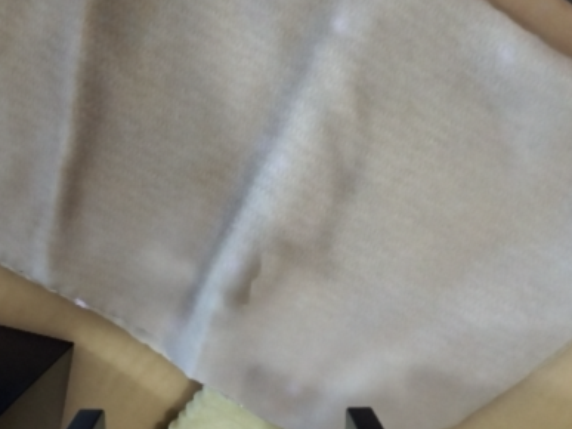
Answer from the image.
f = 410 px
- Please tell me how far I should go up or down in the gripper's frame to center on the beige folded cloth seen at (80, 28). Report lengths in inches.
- 5.6 inches up
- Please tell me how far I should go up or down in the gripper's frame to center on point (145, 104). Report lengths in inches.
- 4.4 inches up
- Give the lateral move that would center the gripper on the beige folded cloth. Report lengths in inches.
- 2.6 inches left
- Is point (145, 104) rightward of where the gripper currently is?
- no
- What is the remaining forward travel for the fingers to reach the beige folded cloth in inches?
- 2.7 inches
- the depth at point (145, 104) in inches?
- 7.6 inches
